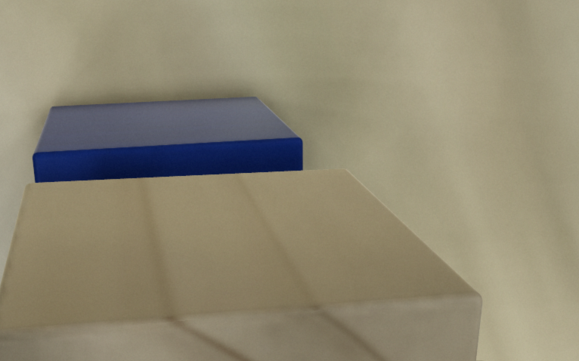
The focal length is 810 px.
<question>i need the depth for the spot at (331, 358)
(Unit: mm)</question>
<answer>85</answer>
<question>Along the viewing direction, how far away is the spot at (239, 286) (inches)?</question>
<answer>3.4</answer>
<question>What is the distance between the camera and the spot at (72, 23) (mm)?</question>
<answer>193</answer>
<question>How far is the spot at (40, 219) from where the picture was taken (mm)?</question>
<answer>107</answer>
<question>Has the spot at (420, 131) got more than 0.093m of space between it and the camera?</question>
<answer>Yes.</answer>
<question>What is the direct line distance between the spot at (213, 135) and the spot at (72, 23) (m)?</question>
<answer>0.056</answer>
